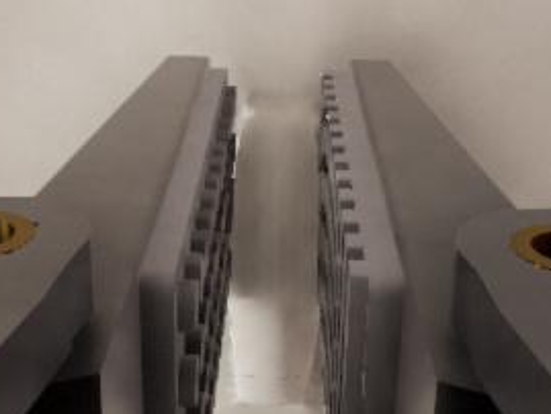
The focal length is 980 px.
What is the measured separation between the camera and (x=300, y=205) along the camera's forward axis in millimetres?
101

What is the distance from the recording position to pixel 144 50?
0.388ft

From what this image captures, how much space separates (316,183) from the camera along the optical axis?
0.343ft

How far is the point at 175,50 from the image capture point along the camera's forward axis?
11.7 cm

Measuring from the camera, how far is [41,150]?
0.121 metres

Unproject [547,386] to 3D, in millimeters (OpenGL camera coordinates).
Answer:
(10, -6, -35)

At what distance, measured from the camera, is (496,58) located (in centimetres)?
12.0

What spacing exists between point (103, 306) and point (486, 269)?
0.76 inches

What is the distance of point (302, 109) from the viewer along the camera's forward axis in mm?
112

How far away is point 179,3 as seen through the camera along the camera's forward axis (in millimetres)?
118

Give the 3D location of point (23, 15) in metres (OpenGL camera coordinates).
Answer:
(-0.031, 0.024, -0.120)

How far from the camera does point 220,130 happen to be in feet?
0.289

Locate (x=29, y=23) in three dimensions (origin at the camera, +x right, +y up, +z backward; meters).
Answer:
(-0.030, 0.023, -0.120)
